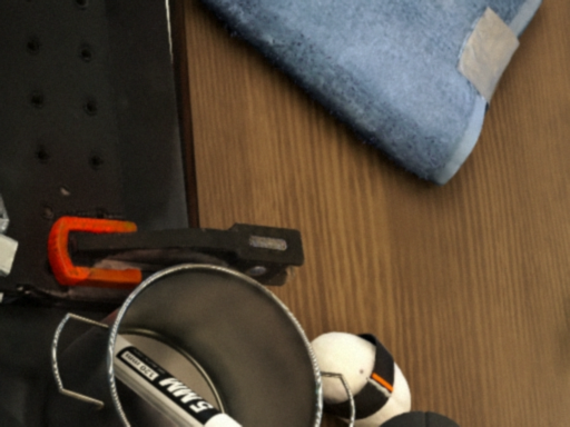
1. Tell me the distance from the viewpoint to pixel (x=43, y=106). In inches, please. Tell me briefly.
Pixel (x=43, y=106) has a depth from the camera of 37.3 inches.
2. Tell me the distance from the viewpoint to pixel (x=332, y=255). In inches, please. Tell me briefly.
Pixel (x=332, y=255) has a depth from the camera of 41.7 inches.
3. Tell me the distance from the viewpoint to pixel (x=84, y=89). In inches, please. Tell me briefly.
Pixel (x=84, y=89) has a depth from the camera of 37.9 inches.
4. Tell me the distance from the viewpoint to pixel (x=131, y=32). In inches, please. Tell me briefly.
Pixel (x=131, y=32) has a depth from the camera of 39.5 inches.
